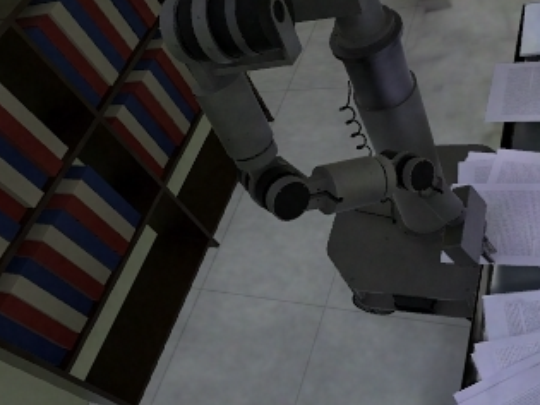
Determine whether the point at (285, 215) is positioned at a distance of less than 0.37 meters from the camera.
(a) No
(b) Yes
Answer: (a)
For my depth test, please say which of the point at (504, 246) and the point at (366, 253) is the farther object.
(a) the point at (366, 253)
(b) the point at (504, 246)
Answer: (a)
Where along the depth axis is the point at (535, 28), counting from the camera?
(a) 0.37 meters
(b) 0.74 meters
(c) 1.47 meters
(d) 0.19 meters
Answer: (c)
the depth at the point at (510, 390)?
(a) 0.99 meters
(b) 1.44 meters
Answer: (a)
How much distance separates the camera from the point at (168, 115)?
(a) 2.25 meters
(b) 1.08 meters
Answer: (a)
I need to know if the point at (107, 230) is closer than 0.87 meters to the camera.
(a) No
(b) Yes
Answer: (a)
